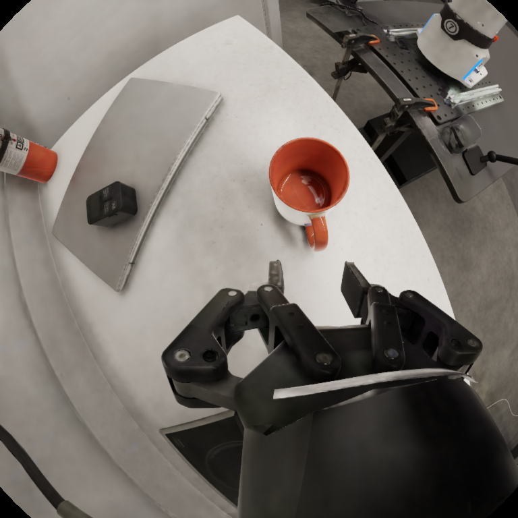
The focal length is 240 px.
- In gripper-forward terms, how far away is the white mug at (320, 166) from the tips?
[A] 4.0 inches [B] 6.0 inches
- [B] 6.0 inches
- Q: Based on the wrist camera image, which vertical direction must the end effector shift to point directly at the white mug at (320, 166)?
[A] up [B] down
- [A] up
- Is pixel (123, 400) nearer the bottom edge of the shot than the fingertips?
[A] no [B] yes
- [B] yes
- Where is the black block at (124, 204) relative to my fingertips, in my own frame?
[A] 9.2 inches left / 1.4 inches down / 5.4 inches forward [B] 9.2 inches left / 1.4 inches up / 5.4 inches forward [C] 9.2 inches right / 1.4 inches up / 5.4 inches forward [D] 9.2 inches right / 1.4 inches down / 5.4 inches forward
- [B] 9.2 inches left / 1.4 inches up / 5.4 inches forward
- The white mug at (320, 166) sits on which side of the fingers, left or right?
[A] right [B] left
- [A] right
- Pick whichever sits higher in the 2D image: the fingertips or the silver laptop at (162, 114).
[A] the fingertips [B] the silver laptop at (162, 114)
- [B] the silver laptop at (162, 114)
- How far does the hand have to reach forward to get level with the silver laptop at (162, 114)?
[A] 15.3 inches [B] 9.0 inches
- [B] 9.0 inches
